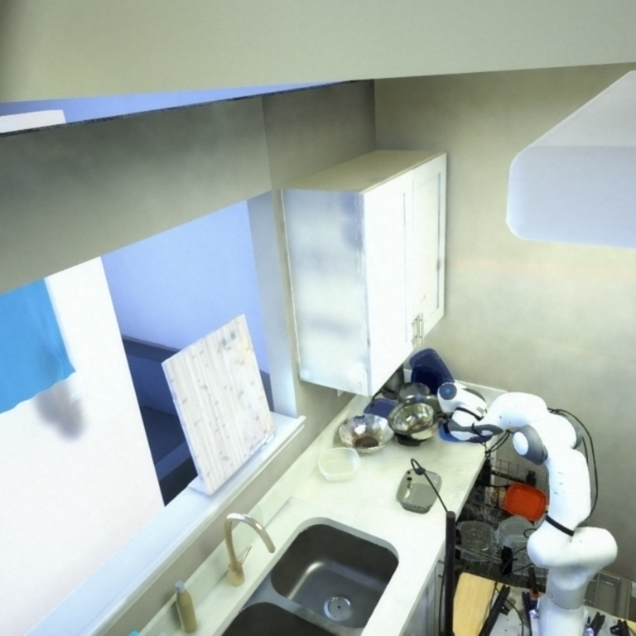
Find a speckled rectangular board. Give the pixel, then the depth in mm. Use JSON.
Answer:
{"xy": [225, 396], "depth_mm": 1934}

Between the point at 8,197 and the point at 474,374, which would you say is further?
the point at 474,374

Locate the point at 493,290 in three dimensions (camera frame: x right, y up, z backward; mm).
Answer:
(793, 125, -2480)

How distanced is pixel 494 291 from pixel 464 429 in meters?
0.781

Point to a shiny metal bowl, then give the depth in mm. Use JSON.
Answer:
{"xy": [370, 433], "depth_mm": 2591}

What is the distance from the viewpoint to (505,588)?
1.940m

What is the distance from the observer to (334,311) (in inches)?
78.23

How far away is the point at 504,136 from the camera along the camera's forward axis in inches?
86.51

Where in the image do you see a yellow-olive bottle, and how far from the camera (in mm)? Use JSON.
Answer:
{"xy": [187, 603], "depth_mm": 1699}

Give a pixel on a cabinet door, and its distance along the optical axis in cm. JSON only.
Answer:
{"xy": [423, 271], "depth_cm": 233.6}

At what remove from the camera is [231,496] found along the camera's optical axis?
1.914 metres

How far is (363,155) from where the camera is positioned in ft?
7.862

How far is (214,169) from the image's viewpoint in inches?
63.56

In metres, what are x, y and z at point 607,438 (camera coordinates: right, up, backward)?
(1.307, -0.544, -2.486)

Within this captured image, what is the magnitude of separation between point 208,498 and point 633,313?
1.796 metres

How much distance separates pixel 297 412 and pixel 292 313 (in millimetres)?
441

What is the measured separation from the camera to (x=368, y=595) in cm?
210.0

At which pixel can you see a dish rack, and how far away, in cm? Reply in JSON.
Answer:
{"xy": [475, 511], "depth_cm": 253.4}

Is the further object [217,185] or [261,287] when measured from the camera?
[261,287]

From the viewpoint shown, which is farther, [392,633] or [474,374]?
[474,374]

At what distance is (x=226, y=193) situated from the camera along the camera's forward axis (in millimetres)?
1674

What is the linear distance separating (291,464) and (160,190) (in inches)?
50.98
